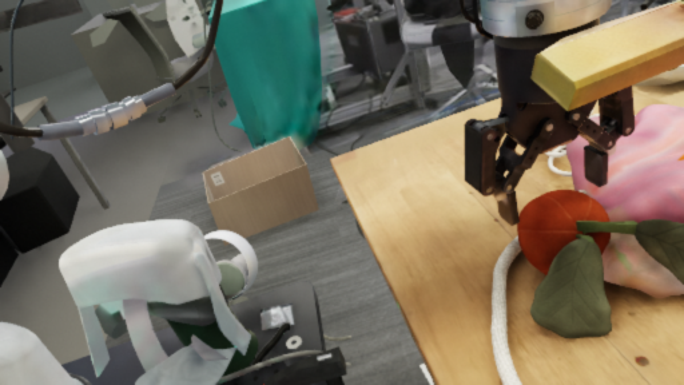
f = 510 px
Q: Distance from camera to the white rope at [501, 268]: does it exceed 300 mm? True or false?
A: true
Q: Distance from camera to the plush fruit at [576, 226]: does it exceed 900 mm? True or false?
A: false
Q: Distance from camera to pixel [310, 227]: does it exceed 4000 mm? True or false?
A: false
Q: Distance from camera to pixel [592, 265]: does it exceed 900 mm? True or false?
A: false
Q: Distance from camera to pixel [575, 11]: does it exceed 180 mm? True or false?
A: true
